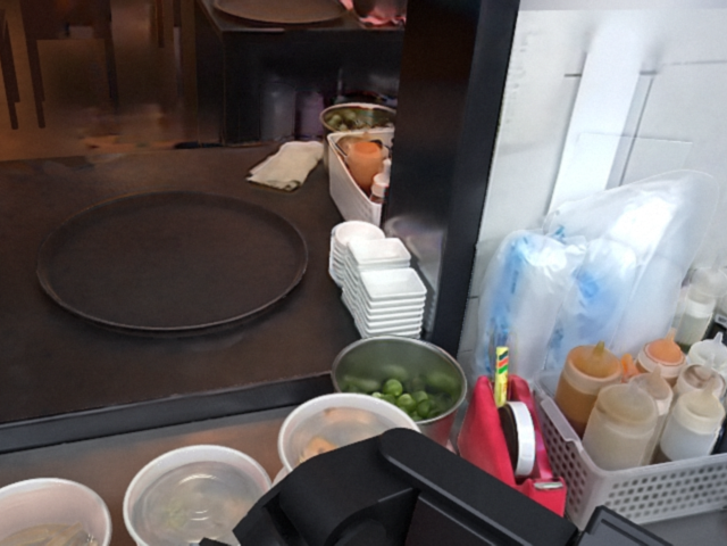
**Who's farther from the camera here, the beige cloth at (299, 155) or the white bag at (652, 226)?**
The beige cloth lies farther out.

**Is the round brown tray at (191, 246) at a shallower depth than the surface at (354, 313)? Answer yes or no.**
no

**How far from the camera would you say the surface at (615, 496) is in cm?**
84.6 cm.

**From this vantage point, how far off is the surface at (352, 251) in cm?**
I'd say 108.8 cm.

**what is distance between the beige cloth at (299, 155) and the round brown tray at (191, 246)
Answer in cm.**
36.5 cm or so.

